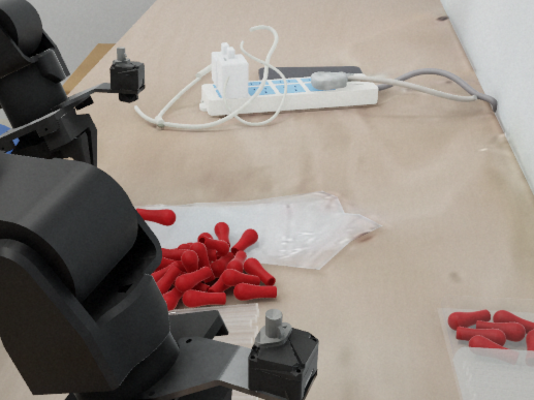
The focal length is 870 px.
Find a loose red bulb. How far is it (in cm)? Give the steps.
Pixel: (211, 299)
Edge pixels: (182, 298), (225, 298)
Span in pixels = 225 - 182 = 43 px
Real span ≈ 3.8 cm
Depth = focal length · real span / span in pixels = 870 · 3.8 / 43 = 76.9 cm
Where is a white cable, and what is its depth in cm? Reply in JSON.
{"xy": [222, 121], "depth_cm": 112.4}
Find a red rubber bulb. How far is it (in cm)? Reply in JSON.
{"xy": [209, 242], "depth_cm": 79.2}
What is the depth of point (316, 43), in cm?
147.8
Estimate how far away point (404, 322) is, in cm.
72.8
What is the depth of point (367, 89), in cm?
119.1
